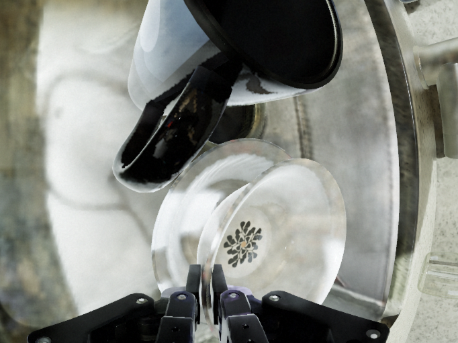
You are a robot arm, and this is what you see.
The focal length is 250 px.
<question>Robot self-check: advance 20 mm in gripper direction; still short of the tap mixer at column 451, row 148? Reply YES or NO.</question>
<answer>YES.</answer>
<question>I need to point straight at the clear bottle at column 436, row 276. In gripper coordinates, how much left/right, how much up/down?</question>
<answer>279 mm to the right; 75 mm down.</answer>
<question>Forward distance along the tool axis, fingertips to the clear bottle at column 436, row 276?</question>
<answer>27 mm.</answer>
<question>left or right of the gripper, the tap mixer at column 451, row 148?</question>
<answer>Right.</answer>
